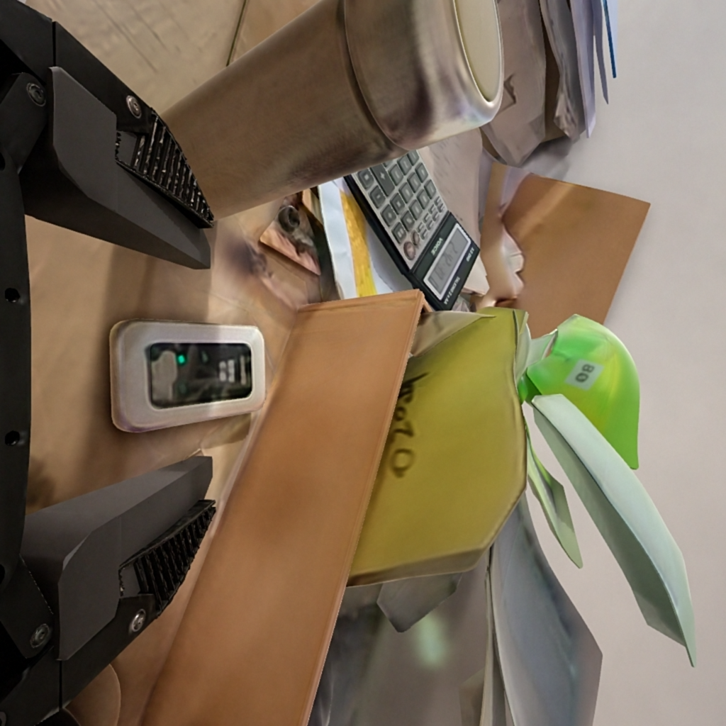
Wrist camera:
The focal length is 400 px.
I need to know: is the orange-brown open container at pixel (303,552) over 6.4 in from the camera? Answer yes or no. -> yes
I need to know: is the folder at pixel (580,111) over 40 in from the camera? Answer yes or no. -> no
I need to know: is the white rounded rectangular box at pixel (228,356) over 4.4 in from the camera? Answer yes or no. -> yes
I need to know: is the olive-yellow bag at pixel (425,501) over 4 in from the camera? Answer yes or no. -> yes
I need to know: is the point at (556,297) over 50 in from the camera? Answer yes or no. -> no
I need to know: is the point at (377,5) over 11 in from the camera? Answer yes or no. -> no
